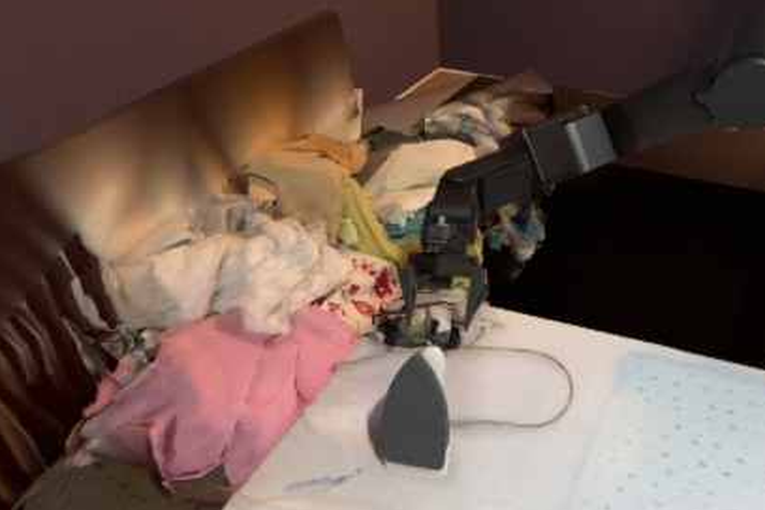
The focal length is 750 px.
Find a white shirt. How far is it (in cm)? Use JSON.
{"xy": [181, 264], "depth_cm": 148.8}
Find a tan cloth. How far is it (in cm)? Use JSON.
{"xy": [309, 166], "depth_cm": 167.7}
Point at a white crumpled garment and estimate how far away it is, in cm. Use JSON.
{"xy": [296, 260], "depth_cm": 155.8}
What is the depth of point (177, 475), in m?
1.306
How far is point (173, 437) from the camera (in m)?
1.298
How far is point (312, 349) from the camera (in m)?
1.431
